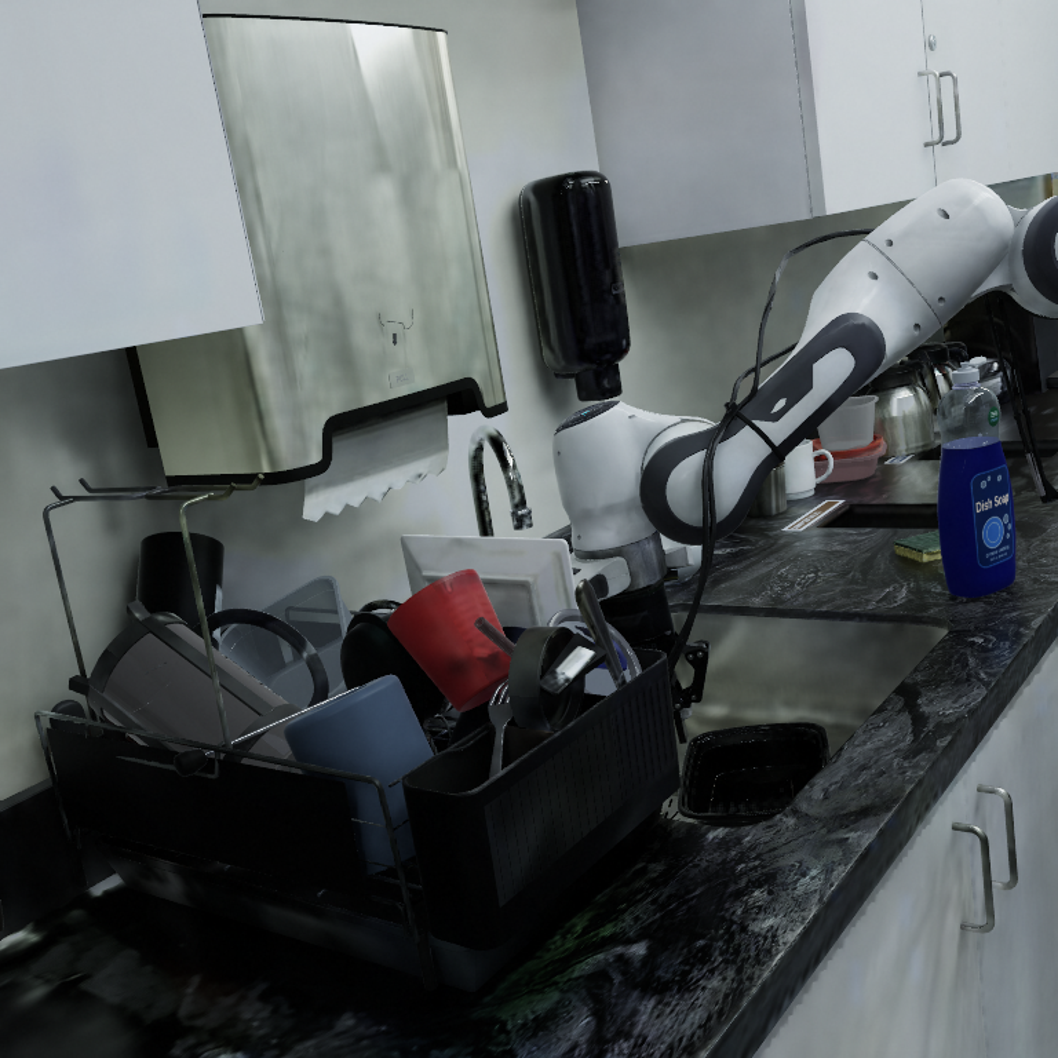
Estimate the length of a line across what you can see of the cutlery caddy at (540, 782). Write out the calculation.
Real size ≈ 11.6 cm
Edges: (504, 731), (596, 861)
Size in the image = √((596 - 504)² + (861 - 731)²) = 159 px
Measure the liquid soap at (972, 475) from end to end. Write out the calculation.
Real size ≈ 24.8 cm
Edges: (966, 383), (981, 596)
Size in the image = √((981 - 966)² + (596 - 383)²) = 214 px
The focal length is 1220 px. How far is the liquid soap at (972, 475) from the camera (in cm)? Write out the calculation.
Depth = focal length · real size / size in the image = 1220 · 24.8 / 214 = 141.4 cm
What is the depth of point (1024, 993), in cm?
131.3
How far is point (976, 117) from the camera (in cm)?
204.3
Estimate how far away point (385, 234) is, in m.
1.077
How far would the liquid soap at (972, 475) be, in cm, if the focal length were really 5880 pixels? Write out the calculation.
Depth = focal length · real size / size in the image = 5880 · 24.8 / 214 = 681.4 cm
